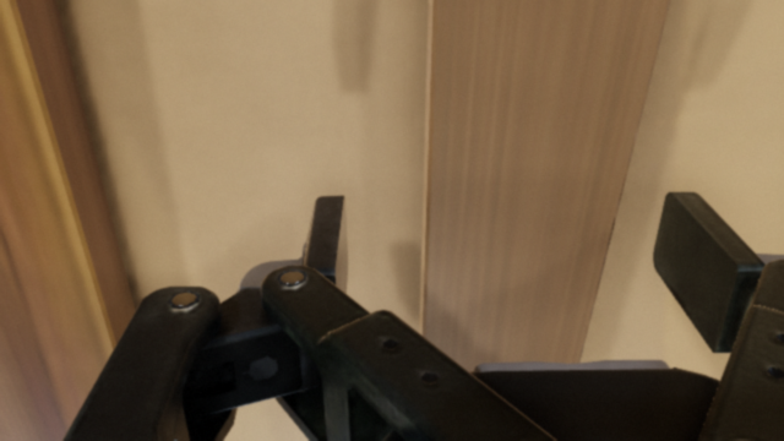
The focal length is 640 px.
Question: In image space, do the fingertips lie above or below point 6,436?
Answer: Above

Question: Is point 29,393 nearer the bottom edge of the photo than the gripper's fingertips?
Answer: Yes

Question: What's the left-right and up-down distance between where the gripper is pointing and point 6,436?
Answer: Left by 15.6 centimeters; down by 8.6 centimeters

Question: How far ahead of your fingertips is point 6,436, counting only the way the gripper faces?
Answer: 0.5 centimeters

